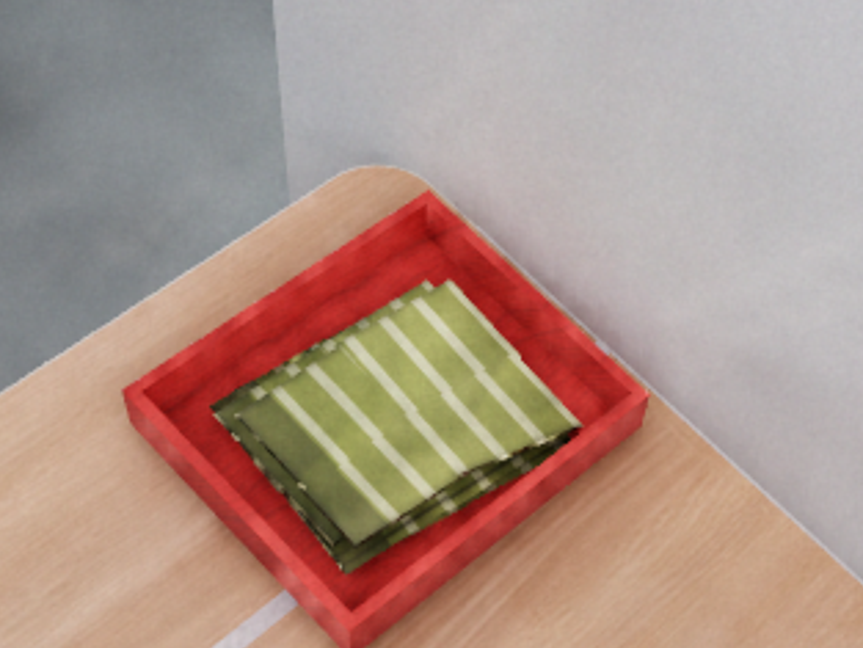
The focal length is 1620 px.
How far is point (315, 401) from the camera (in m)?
0.980
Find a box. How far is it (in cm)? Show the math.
Location: (255, 346)
Opposite edges: (230, 529), (533, 287)
Apparent size = sqrt((533 - 230)^2 + (529 - 287)^2) = 388 px
True size: about 24.1 cm
Distance = focal length * true size / apparent size = 1620 * 24.1 / 388 = 100.6 cm
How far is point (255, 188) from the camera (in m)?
1.997
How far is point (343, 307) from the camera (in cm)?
103.8
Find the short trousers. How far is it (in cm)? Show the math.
Location: (398, 381)
Opposite edges: (276, 490), (517, 353)
Apparent size = sqrt((517 - 276)^2 + (490 - 353)^2) = 277 px
True size: about 17.3 cm
Distance = focal length * true size / apparent size = 1620 * 17.3 / 277 = 101.2 cm
